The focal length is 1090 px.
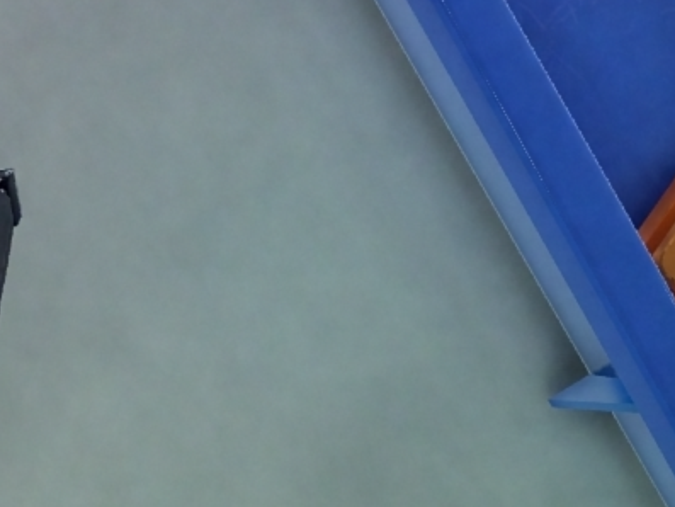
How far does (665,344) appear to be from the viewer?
176mm

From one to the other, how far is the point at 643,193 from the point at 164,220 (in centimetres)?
10.4

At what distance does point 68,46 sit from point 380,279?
82mm

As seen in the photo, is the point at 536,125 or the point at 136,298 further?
the point at 136,298

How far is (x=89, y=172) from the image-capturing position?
0.737ft

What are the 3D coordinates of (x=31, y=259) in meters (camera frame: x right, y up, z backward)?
(-0.063, -0.001, -0.221)

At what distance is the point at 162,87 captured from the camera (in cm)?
22.9

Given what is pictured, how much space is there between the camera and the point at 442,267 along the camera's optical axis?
236mm

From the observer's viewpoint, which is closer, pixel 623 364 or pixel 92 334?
pixel 623 364

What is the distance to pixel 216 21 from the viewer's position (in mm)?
233

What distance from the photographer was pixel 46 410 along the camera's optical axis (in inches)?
8.58

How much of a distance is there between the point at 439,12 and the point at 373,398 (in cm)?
8.8

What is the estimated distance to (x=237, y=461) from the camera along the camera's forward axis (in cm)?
22.4

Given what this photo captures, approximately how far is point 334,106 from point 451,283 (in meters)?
0.046

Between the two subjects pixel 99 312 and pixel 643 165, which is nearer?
pixel 99 312

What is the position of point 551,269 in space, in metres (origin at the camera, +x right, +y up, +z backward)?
(0.043, -0.003, -0.223)

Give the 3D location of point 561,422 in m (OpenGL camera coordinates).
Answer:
(0.047, -0.036, -0.236)

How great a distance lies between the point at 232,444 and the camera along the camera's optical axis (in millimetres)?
224

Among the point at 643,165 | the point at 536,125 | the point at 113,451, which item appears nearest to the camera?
the point at 536,125

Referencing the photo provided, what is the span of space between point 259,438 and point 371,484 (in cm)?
2.5

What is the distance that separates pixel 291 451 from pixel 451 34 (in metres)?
0.095

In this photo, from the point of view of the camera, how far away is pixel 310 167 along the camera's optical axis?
0.233m

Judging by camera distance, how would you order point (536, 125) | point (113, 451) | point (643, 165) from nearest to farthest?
1. point (536, 125)
2. point (113, 451)
3. point (643, 165)
